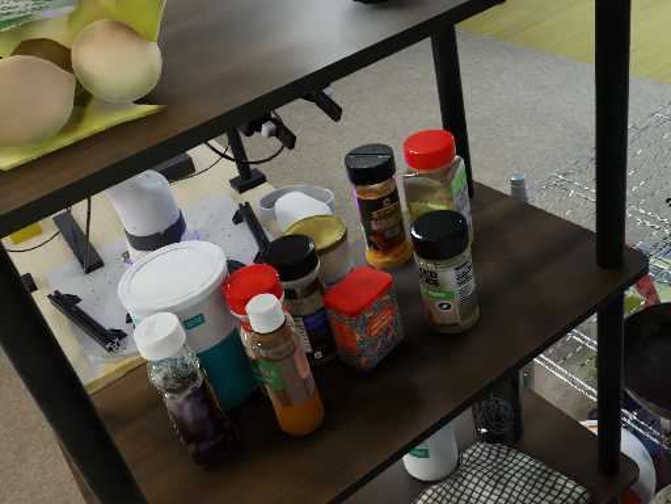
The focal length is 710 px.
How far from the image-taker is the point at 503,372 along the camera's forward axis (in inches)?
26.54

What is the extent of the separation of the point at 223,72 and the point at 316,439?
350 mm

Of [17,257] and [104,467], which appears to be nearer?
[104,467]

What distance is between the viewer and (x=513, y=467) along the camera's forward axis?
0.976 meters

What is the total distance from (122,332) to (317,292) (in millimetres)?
850

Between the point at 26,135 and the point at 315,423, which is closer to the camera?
the point at 26,135

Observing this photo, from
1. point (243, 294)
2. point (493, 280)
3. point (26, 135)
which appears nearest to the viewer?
point (26, 135)

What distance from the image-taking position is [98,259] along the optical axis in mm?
1643

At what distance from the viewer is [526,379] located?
1.312 m

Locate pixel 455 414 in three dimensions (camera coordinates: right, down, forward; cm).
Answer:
(11.0, 14.8, 65.4)

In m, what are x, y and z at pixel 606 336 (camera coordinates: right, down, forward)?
(0.309, 0.096, 0.815)

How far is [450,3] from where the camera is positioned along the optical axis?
1.583 feet

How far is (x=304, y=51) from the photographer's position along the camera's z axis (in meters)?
0.465

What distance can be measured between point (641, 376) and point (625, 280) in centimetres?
46.8

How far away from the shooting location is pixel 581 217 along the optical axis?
260.4 centimetres

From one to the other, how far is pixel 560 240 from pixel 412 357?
0.239 meters

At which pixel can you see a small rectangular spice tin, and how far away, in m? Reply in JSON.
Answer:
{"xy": [379, 331], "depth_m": 0.705}

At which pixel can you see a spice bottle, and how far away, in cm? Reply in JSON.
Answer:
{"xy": [442, 305], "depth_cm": 71.0}

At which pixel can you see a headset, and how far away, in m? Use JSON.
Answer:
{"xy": [295, 200], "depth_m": 1.593}

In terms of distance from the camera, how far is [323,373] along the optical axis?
72.4cm
